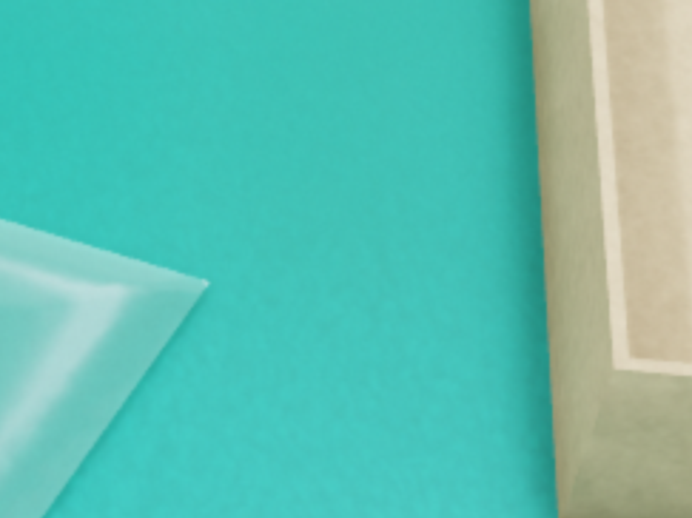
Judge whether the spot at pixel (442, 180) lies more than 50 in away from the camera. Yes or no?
no
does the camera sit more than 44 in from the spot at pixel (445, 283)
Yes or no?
no
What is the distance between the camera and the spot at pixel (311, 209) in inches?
~23.0 in
